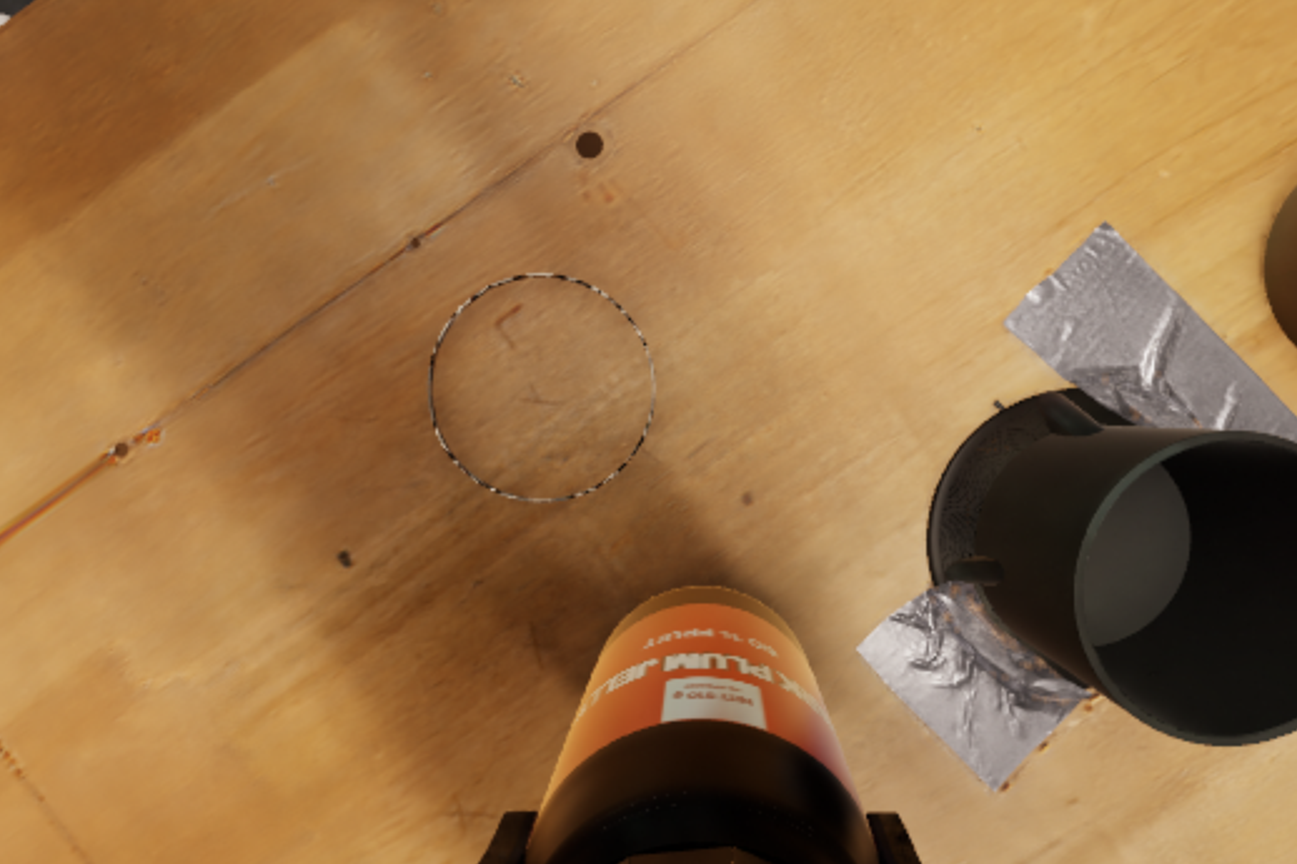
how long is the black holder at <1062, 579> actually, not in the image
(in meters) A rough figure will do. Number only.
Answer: 0.17
